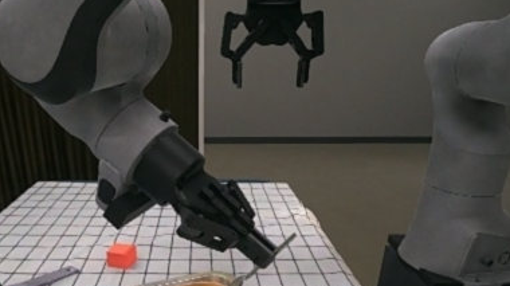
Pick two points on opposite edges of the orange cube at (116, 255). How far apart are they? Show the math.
Physical size ~ 5.3 cm
Edges: (106, 254), (136, 258)
Apparent size = sqrt((136 - 106)**2 + (258 - 254)**2) = 30 px
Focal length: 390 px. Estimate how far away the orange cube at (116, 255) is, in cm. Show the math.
Distance from the camera = focal length * physical size / apparent size = 390 * 5.3 / 30 = 68.9 cm
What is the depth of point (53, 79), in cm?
31.0
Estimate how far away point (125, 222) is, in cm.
44.7
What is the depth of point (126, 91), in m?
0.417
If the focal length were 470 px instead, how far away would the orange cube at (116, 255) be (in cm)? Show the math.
Distance from the camera = focal length * physical size / apparent size = 470 * 5.3 / 30 = 83.0 cm
